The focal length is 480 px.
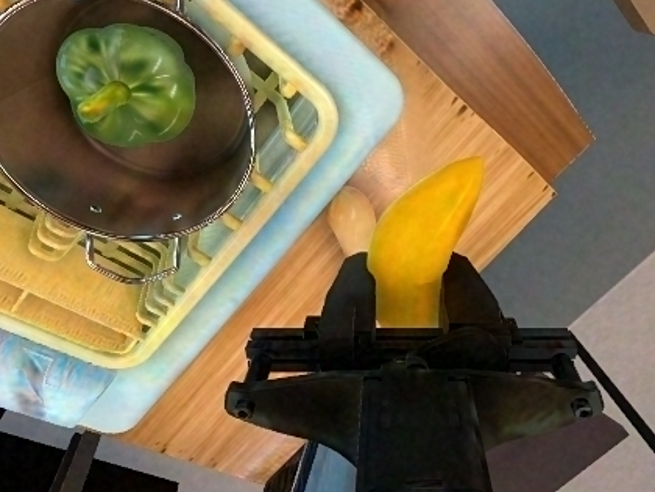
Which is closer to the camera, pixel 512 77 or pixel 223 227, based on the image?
pixel 223 227

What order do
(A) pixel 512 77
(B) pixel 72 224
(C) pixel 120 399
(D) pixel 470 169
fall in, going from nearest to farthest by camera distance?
(D) pixel 470 169, (B) pixel 72 224, (C) pixel 120 399, (A) pixel 512 77

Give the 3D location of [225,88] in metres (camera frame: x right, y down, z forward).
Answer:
(-0.050, -0.079, 0.247)

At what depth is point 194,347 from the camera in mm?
275

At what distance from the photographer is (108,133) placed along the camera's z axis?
0.20 meters

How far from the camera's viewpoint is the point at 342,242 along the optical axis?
1.036 ft

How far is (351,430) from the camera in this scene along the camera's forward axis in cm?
13.4

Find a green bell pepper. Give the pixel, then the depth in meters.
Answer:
(142,100), 0.192 meters

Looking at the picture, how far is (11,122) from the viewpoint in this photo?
20.3 cm

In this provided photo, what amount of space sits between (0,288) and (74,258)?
3.2cm

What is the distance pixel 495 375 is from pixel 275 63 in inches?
5.73

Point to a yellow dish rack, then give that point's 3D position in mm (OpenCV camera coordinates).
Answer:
(36, 266), at (-137, 10, 248)

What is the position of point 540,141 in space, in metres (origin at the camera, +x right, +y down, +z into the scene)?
(0.156, -0.077, 0.333)

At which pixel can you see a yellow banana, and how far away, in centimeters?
[431, 216], 14.8 centimeters

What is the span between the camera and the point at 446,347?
0.417 feet

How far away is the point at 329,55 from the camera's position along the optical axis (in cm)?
20.4

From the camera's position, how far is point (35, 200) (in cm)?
20.1

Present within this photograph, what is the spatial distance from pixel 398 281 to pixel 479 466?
2.72 inches

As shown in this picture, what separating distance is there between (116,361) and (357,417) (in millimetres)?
176

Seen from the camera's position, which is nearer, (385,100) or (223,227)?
(385,100)
